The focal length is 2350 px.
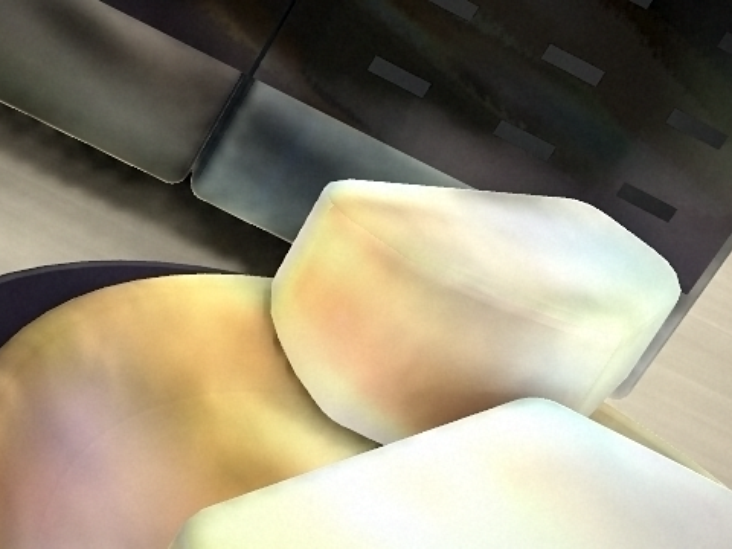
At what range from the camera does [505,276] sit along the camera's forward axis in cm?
47.6

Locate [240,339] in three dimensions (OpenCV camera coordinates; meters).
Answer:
(-0.026, 0.013, 0.480)

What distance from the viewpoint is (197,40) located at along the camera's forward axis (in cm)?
51.8

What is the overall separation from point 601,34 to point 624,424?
8.6 cm

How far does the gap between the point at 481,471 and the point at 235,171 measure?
0.12 meters

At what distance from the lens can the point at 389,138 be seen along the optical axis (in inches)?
20.80

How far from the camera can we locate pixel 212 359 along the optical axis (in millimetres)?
473

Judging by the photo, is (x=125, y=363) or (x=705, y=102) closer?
(x=125, y=363)

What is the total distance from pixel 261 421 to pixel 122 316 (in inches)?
1.60

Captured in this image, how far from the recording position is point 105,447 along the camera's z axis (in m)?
0.44

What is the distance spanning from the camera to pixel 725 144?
0.53 metres

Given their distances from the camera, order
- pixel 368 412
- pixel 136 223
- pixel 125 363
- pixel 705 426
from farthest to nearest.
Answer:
pixel 705 426 > pixel 136 223 > pixel 368 412 > pixel 125 363

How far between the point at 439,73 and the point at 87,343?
0.386 feet

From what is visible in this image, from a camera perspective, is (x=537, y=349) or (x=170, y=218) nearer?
(x=537, y=349)

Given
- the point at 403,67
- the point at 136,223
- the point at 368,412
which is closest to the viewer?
the point at 368,412

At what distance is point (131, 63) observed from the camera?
52.2 centimetres

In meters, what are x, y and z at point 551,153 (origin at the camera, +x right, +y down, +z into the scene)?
(0.042, -0.027, 0.529)

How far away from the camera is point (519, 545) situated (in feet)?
1.42

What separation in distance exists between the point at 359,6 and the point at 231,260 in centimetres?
8.4

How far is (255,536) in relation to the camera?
1.296 feet

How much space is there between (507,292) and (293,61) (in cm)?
8.2

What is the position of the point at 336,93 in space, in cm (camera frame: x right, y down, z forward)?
(-0.7, -4.0, 52.4)

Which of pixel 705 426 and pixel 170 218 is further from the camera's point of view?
pixel 705 426
